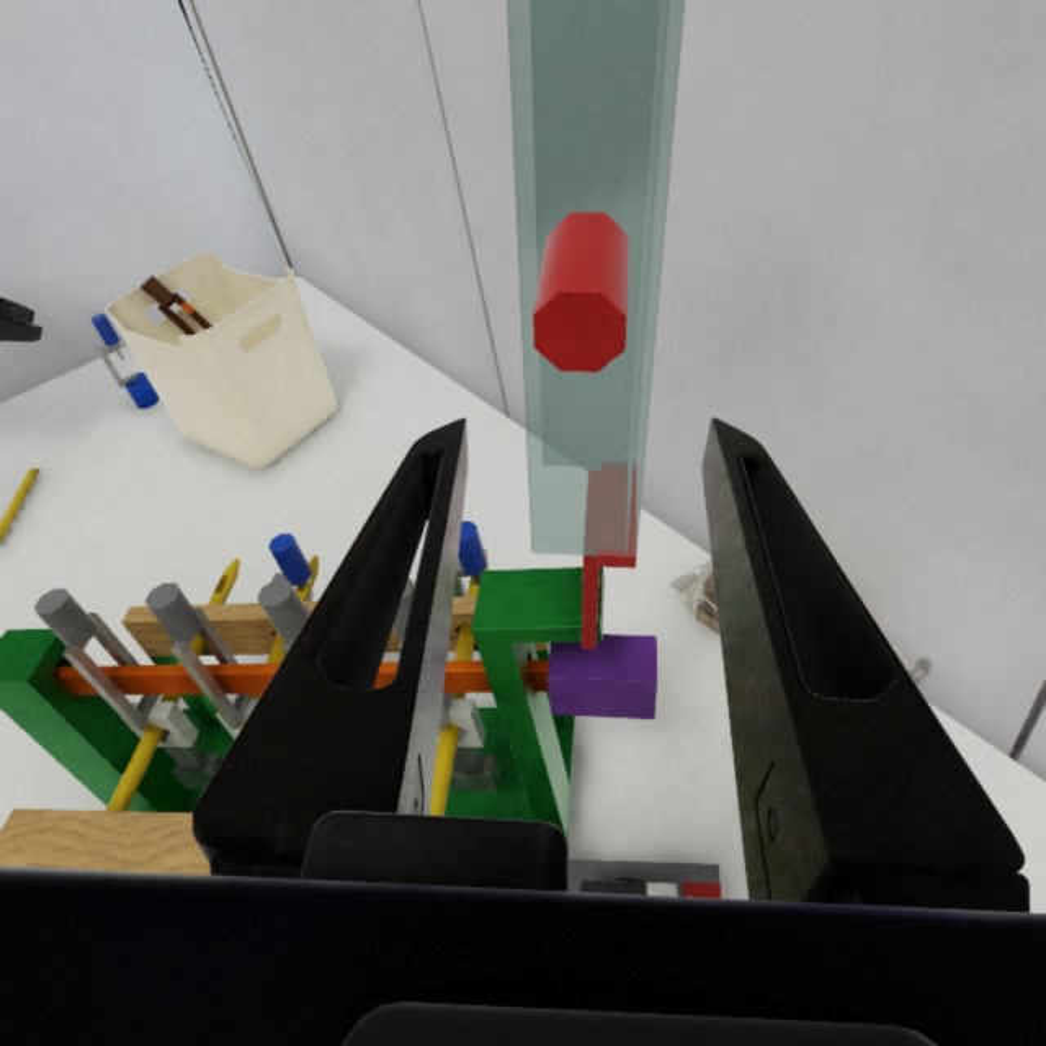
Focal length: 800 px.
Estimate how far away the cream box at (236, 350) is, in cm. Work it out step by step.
Real size ≈ 16.9 cm
Edge pixels: (180, 261), (294, 442)
Apparent size = sqrt((294 - 180)^2 + (442 - 261)^2) = 214 px
Distance = focal length * real size / apparent size = 800 * 16.9 / 214 = 63.2 cm
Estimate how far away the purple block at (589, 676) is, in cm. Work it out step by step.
Real size ≈ 3.8 cm
Edge pixels: (547, 676), (656, 676)
Apparent size = 656 - 547 = 109 px
Distance = focal length * real size / apparent size = 800 * 3.8 / 109 = 27.9 cm
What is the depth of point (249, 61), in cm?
67.8
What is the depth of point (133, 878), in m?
0.05
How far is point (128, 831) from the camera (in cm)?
29.7
